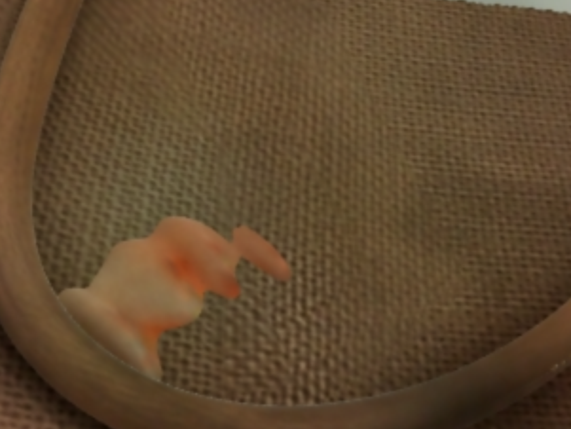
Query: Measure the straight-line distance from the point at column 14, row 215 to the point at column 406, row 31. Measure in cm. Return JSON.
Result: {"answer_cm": 12.5}
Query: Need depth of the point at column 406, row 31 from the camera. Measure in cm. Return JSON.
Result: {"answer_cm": 28.0}
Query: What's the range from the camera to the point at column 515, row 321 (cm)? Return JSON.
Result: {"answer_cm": 22.7}
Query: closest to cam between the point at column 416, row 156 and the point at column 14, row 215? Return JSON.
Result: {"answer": "point at column 14, row 215"}
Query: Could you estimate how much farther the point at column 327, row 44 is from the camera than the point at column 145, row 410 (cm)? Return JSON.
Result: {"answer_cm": 9.3}
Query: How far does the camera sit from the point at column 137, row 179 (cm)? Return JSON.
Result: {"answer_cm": 23.4}
